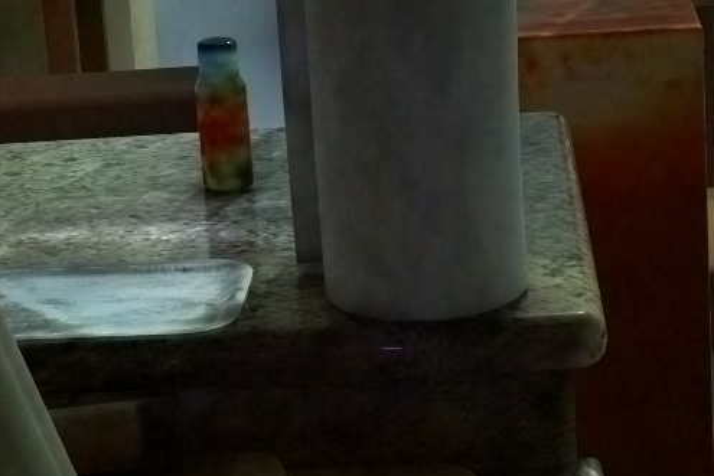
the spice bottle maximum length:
0.11 metres
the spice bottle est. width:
0.04 metres
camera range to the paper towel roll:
1.97 metres
